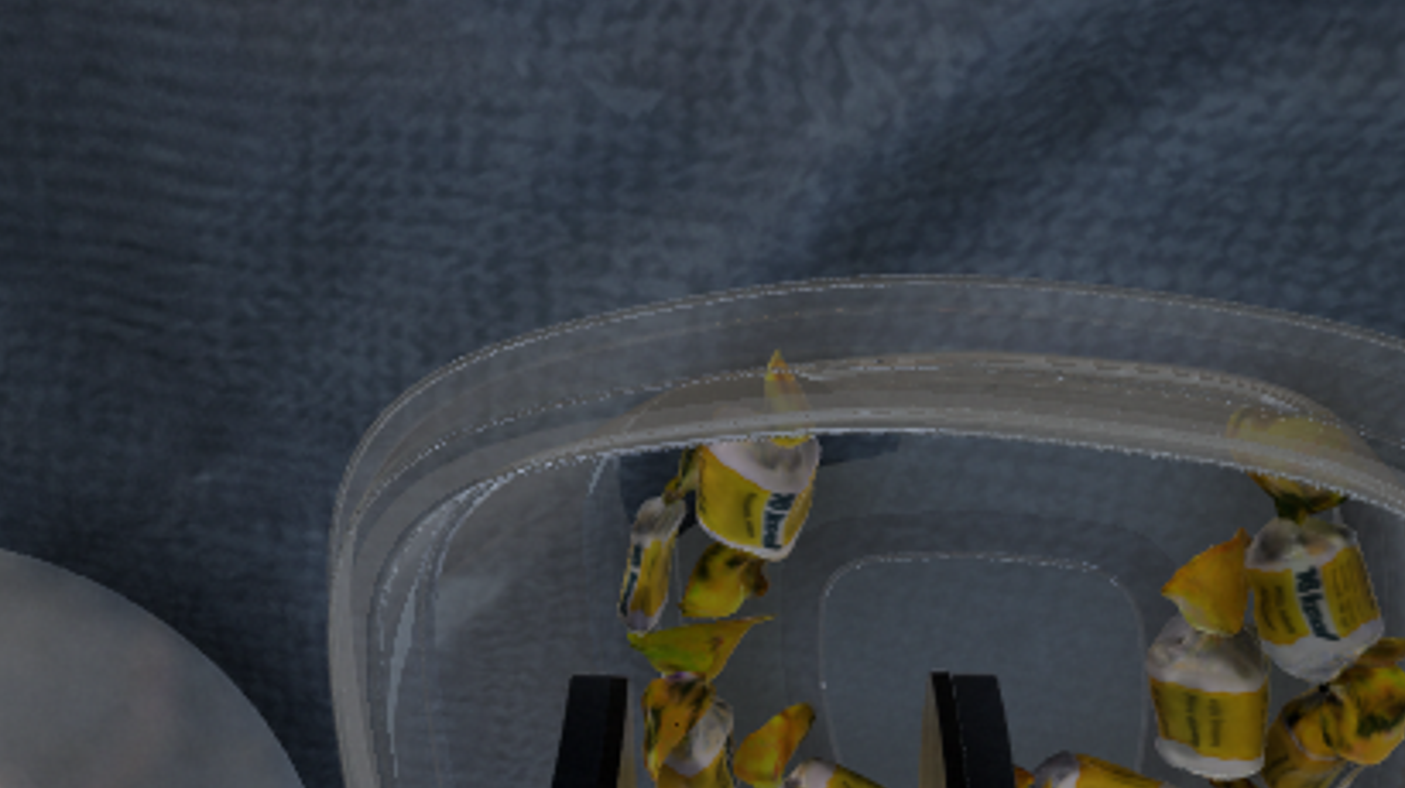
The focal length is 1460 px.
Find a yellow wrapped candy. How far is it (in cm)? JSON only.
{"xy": [745, 512], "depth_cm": 22.2}
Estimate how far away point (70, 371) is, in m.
0.262
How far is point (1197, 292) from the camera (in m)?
0.203
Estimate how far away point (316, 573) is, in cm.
27.1
